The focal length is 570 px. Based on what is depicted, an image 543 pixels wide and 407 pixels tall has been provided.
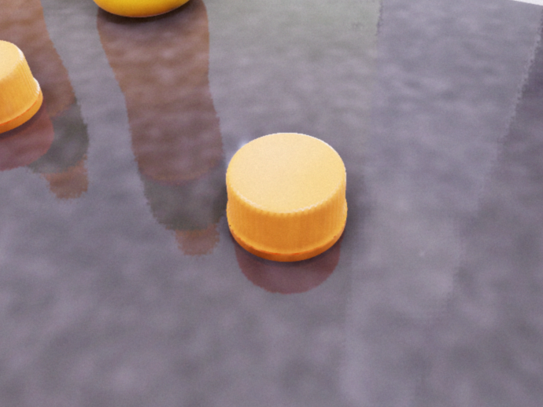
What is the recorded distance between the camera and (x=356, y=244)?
14.8 centimetres

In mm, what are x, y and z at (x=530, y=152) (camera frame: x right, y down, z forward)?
(76, -15, 170)

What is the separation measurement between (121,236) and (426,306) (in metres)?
0.080

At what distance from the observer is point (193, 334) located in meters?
0.131

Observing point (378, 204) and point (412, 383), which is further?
point (378, 204)

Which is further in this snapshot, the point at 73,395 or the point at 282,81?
the point at 282,81

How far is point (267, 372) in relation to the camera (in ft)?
0.407

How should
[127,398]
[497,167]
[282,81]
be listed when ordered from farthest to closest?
[282,81]
[497,167]
[127,398]

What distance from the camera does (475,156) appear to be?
16.9cm

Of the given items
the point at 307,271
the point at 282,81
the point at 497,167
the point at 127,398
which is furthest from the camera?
the point at 282,81

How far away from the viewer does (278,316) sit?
134 mm

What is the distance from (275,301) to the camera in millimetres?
137

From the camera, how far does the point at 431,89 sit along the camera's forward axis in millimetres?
192

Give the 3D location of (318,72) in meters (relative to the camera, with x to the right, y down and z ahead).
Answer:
(0.016, -0.046, 0.202)

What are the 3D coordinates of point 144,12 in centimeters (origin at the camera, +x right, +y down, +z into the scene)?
(-5.0, -7.5, 22.7)

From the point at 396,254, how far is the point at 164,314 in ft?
0.195

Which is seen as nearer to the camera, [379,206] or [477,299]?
[477,299]

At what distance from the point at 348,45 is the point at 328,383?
134 mm

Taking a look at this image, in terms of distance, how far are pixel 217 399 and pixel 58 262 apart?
0.058 metres

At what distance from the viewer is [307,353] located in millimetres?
127

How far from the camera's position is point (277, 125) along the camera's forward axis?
0.183 metres

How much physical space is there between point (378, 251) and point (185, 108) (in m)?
0.084

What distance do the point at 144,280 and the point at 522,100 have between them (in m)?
0.132
